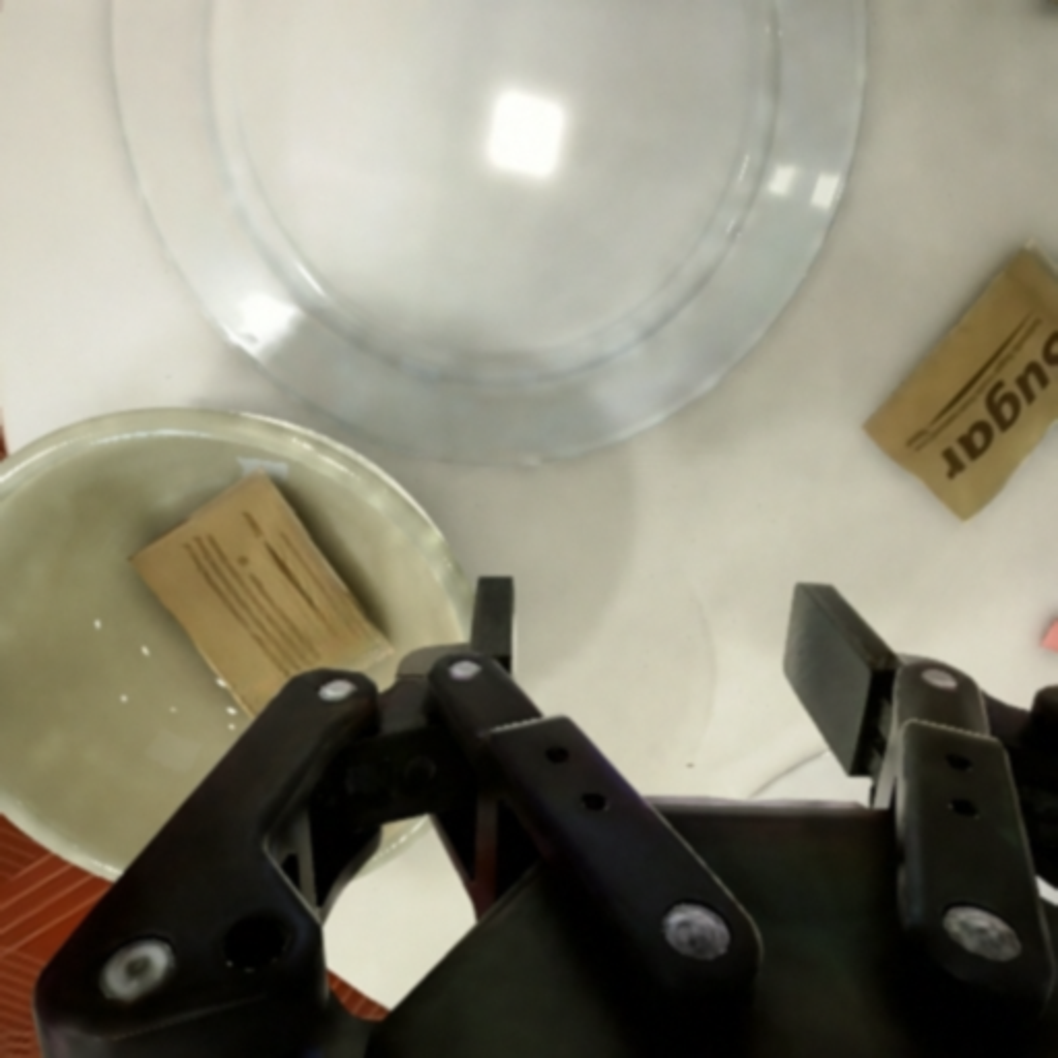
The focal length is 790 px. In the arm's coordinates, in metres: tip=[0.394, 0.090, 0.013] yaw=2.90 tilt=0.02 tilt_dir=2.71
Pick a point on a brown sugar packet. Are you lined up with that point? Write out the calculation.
Brown sugar packet: pixel (1013, 377)
Going straight down, the gripper lands at: (604, 507)
Error right in the image ≈ 0.113 m
Error up in the image ≈ 0.044 m
Image right, in the arm's axes = (cos(yaw), sin(yaw)) = (cos(2.90), sin(2.90)) = (-0.971, 0.239)
Image up, in the arm's axes = (-sin(yaw), cos(yaw)) = (-0.239, -0.971)
Move = error right × image right + error up × image up = 0.113 × (-0.971, 0.239) + 0.044 × (-0.239, -0.971) = (-0.120, -0.016) m
Target = tip + move = (0.394, 0.090) + (-0.120, -0.016) = (0.274, 0.074) m
Length of the move = √((-0.120)² + (-0.016)²) = 0.121 m
Lined up (within 0.02 m)? 0.121 ≥ 0.02, so no
